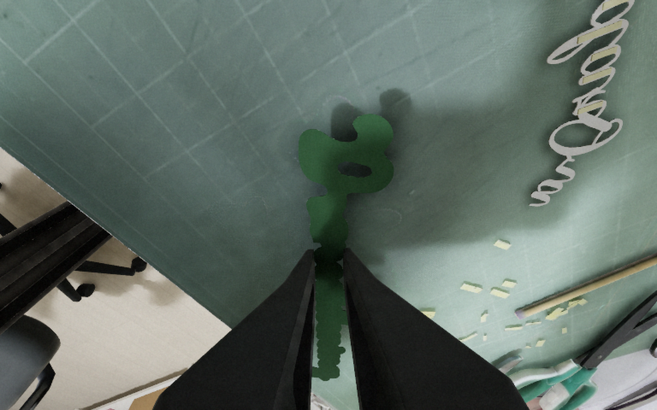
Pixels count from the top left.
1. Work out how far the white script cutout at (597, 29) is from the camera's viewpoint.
Around 9.0 centimeters.
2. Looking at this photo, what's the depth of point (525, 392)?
Around 22.3 centimeters.
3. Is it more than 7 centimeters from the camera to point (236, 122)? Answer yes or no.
Yes.
